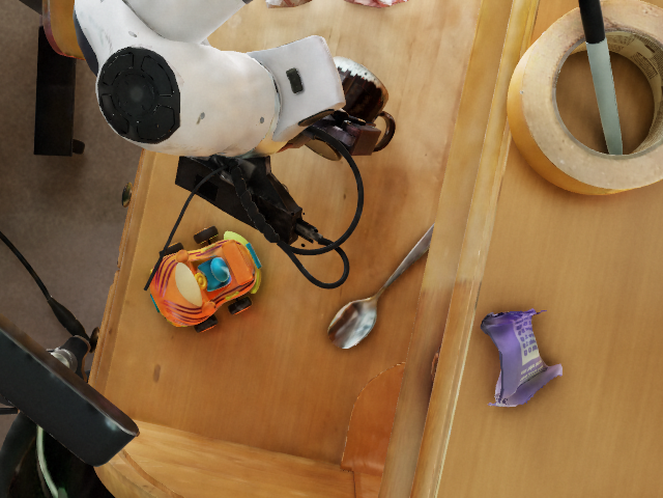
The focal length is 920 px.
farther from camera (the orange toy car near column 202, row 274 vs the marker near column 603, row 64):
the orange toy car
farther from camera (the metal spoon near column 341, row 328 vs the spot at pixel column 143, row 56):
the metal spoon near column 341, row 328
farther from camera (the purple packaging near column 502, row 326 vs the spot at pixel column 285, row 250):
the spot at pixel column 285, row 250
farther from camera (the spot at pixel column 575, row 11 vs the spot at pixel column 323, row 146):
the spot at pixel column 323, row 146
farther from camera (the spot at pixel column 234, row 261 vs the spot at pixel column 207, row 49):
the spot at pixel column 234, row 261
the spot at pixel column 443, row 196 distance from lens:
66.6cm
